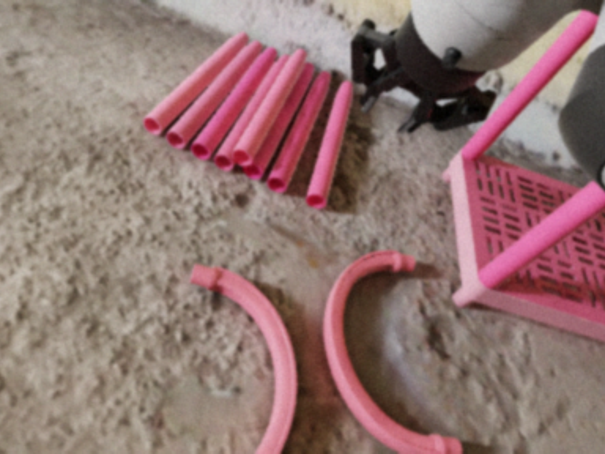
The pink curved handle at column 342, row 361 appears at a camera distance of 0.47 m.
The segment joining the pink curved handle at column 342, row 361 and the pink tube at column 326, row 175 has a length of 0.23 m.
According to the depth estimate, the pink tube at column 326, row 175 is 0.60 m from the camera.
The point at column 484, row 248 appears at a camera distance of 0.58 m.
